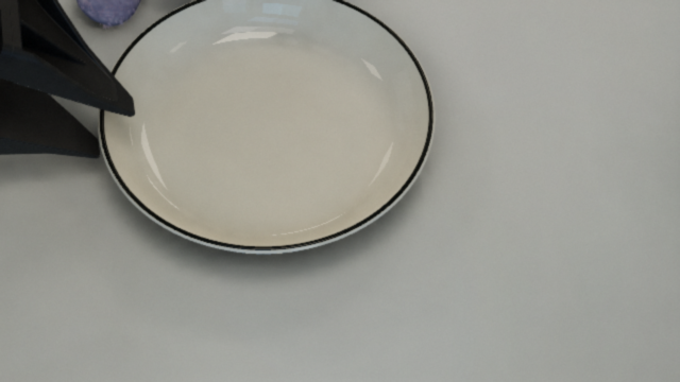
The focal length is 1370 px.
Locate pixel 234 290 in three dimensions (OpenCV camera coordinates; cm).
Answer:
(-5.6, 5.2, 72.2)

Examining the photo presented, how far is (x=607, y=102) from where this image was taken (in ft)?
2.617

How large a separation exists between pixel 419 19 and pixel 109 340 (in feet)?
0.911

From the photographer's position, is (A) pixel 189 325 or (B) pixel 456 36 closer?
(A) pixel 189 325

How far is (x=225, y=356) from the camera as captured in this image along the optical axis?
2.296 ft

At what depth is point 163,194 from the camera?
29.13 inches

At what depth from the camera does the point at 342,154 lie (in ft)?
2.491

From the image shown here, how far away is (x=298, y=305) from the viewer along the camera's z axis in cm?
71.8

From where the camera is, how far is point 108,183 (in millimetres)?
760

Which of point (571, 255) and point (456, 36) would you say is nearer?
point (571, 255)

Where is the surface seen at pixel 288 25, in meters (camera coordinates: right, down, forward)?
(-0.030, -0.097, 0.804)

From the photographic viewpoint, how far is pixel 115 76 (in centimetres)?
76.1

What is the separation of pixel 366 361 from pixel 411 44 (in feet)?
0.708

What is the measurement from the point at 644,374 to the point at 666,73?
20.2 centimetres

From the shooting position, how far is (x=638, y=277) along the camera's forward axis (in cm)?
73.0

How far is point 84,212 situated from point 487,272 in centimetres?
22.2

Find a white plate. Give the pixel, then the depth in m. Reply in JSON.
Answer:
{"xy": [221, 167], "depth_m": 0.754}

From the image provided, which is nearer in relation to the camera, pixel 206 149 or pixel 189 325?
pixel 189 325
